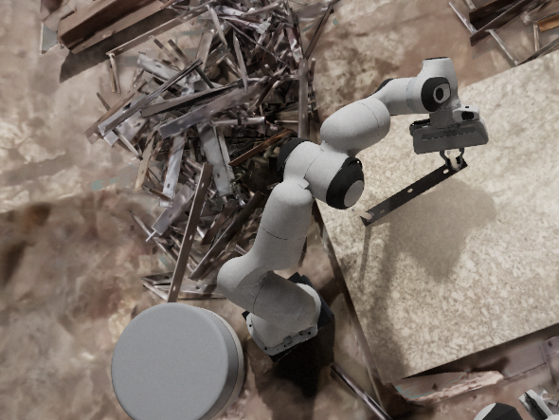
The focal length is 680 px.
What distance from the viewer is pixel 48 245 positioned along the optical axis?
7.479ft

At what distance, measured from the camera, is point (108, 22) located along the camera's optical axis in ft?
7.72

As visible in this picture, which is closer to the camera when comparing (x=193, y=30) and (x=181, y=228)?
(x=181, y=228)

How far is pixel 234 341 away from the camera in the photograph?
1.98 metres

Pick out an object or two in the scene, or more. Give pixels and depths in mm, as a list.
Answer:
- grey round drum (162, 388): 1904 mm
- pale pinkish-brown scrap (429, 394): 1861 mm

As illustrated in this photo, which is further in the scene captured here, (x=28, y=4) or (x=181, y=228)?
(x=28, y=4)

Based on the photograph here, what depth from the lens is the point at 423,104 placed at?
66.50 inches

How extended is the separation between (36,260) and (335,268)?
1000 mm

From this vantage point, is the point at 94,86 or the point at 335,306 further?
the point at 94,86

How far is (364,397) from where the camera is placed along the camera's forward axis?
74.43 inches

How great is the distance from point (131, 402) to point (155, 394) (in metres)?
0.07

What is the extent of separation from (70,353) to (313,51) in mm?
1232

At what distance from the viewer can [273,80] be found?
6.558ft

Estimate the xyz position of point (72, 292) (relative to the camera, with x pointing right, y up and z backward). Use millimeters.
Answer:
(-664, -264, -2220)

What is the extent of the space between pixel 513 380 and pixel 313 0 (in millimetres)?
1340

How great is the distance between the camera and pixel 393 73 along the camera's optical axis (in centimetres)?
212.6

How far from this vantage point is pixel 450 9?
2.13 metres

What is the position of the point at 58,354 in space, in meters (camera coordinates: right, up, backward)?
(-0.696, -0.453, -2.186)
